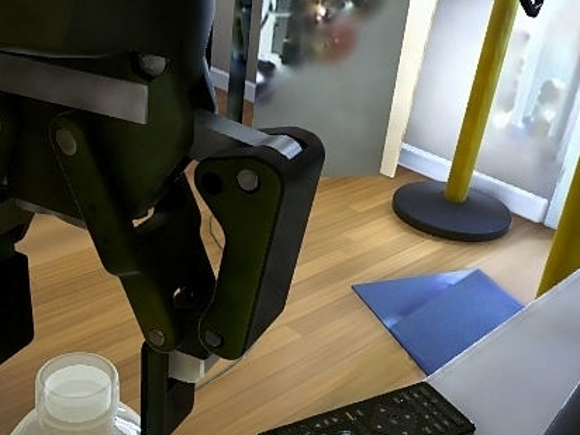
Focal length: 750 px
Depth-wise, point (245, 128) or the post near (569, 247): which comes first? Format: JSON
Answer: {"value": "point (245, 128)"}
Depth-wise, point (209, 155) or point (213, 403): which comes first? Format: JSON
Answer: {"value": "point (209, 155)"}
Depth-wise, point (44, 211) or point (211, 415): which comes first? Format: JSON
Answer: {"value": "point (44, 211)"}
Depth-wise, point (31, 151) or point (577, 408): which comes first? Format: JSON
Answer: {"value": "point (31, 151)"}
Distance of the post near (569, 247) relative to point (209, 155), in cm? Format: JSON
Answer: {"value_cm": 116.2}
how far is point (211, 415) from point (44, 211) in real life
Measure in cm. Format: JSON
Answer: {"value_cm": 127.1}
